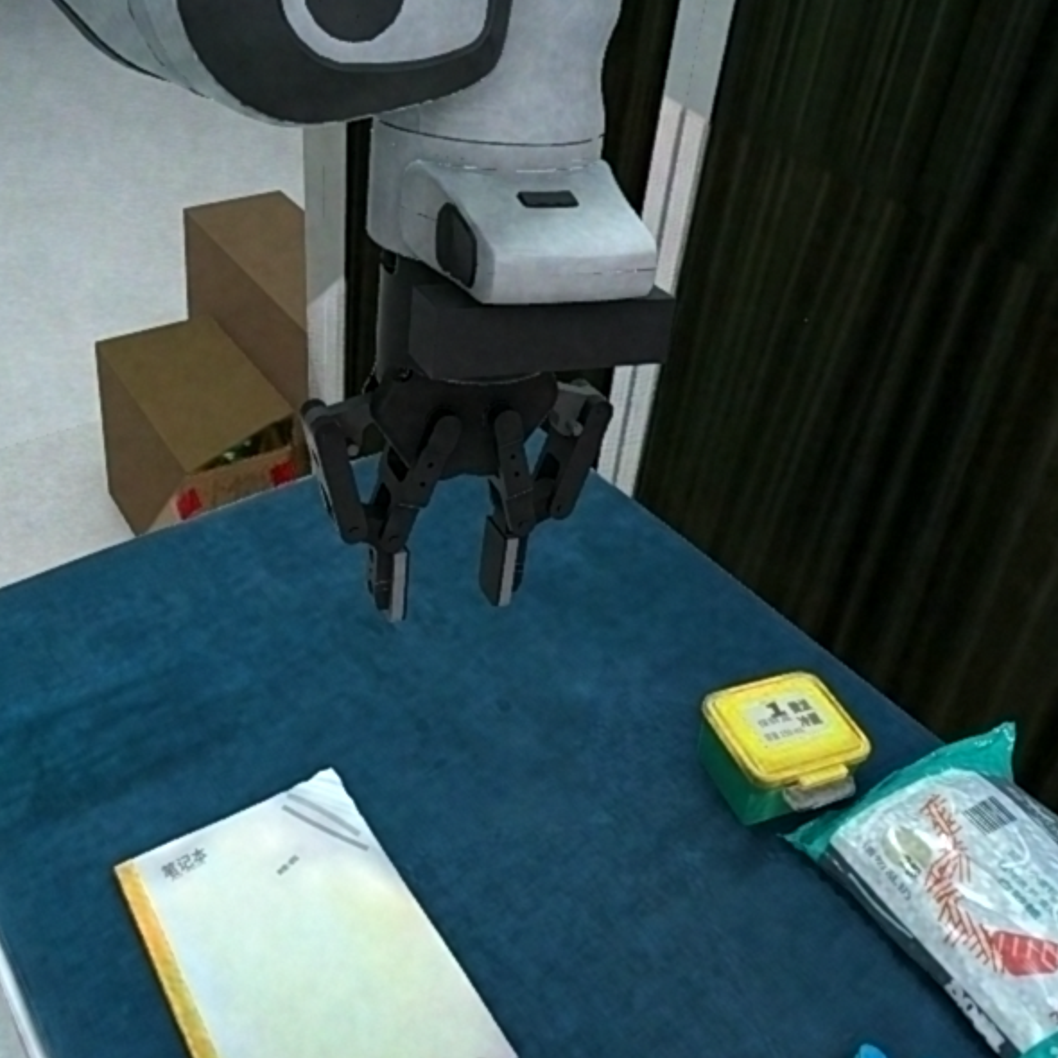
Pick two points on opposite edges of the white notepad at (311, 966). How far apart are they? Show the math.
Physical span ≈ 14.8 cm
Edges: (179, 1028), (424, 915)
Span in pixels = sqrt((424 - 179)^2 + (1028 - 915)^2) = 270 px
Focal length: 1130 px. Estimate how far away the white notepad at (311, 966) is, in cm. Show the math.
Distance from the camera = focal length * physical span / span in pixels = 1130 * 14.8 / 270 = 61.9 cm
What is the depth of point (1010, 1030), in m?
0.610
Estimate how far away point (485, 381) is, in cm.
43.6
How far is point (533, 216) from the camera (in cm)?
37.9
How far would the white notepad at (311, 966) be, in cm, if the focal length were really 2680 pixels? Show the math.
Distance from the camera = focal length * physical span / span in pixels = 2680 * 14.8 / 270 = 146.9 cm
